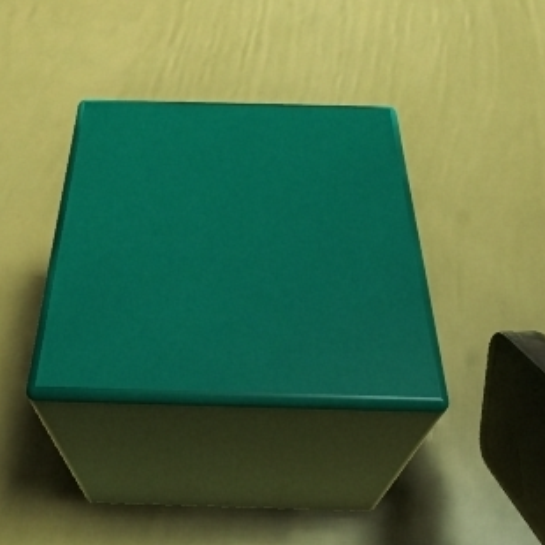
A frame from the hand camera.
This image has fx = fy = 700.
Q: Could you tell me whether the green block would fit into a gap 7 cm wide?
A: Yes
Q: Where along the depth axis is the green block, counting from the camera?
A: 8.4 cm
